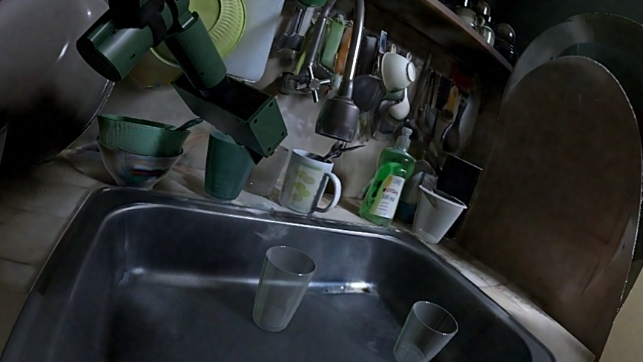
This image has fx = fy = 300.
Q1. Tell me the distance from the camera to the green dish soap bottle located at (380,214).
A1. 607 mm

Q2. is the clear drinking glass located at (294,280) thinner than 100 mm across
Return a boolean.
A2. true

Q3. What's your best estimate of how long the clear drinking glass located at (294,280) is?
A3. 123 mm

